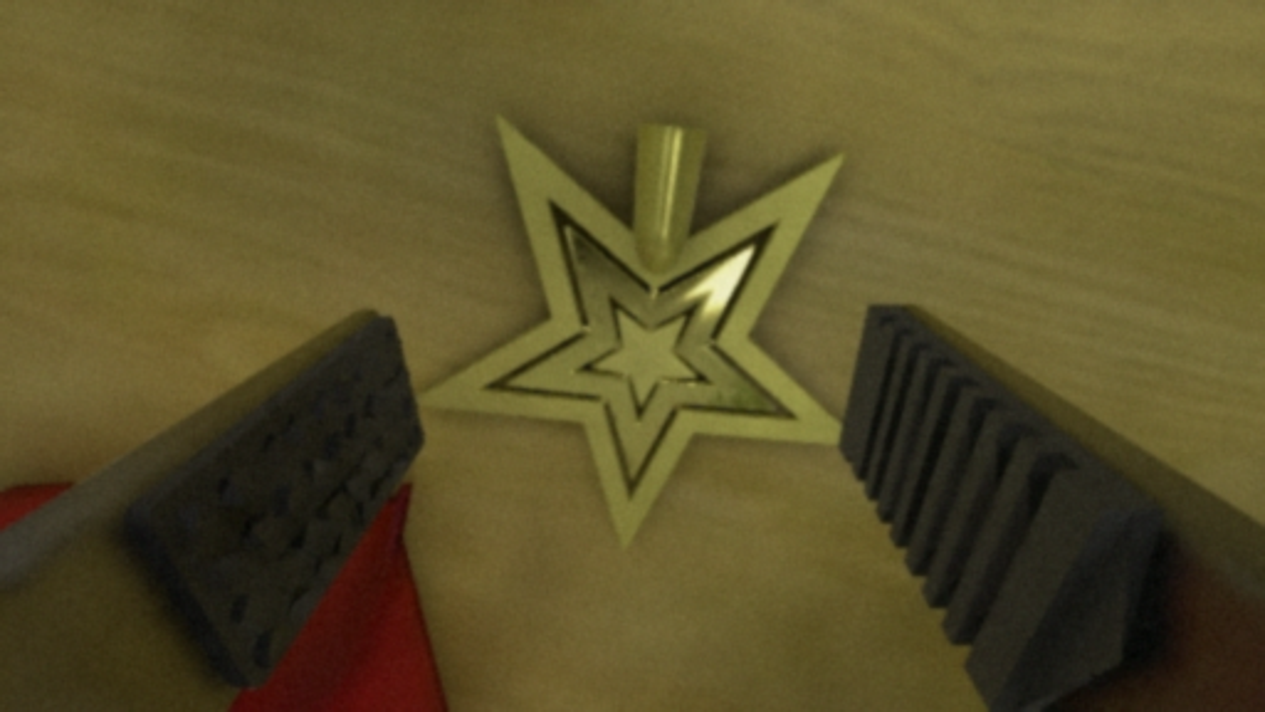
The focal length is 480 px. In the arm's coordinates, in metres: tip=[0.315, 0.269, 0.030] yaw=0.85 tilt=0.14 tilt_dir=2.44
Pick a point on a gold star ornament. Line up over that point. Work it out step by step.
Gold star ornament: pixel (665, 181)
Going straight down, the gripper lands at: (641, 281)
Error right in the image ≈ 0.007 m
Error up in the image ≈ 0.030 m
Image right, in the arm's axes = (cos(yaw), sin(yaw)) = (cos(0.85), sin(0.85)) = (0.660, 0.751)
Image up, in the arm's axes = (-sin(yaw), cos(yaw)) = (-0.751, 0.660)
Move = error right · image right + error up · image up = 0.007 · (0.660, 0.751) + 0.030 · (-0.751, 0.660) = (-0.018, 0.025) m
Goal = tip + move = (0.315, 0.269) + (-0.018, 0.025) = (0.297, 0.294) m
Distance to move = √((-0.018)² + 0.025²) = 0.031 m
Lined up before the move (within 0.02 m)? 0.031 ≥ 0.02, so no
